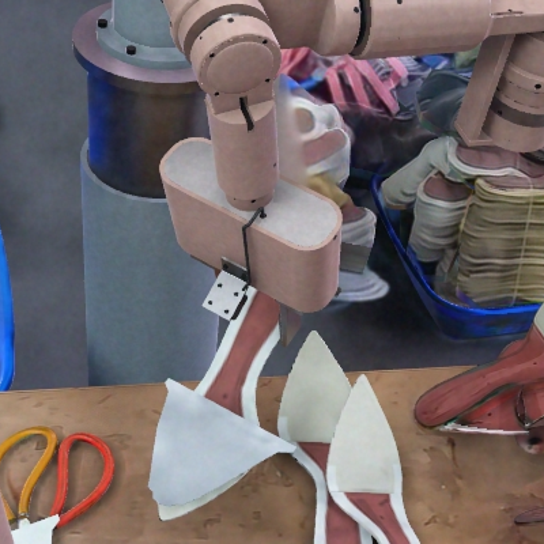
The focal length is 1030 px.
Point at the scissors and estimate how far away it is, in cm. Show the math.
Pixel: (95, 497)
Endpoints: (58, 481), (108, 487)
Apparent size = √((108 - 58)² + (487 - 481)²) = 50 px
Actual size ≈ 4.6 cm
Depth = focal length · actual size / apparent size = 1030 · 4.6 / 50 = 94.8 cm
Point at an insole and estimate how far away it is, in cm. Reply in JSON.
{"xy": [365, 468], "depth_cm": 98.5}
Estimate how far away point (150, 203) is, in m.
1.155
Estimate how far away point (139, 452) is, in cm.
100.5
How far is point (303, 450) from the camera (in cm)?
102.7
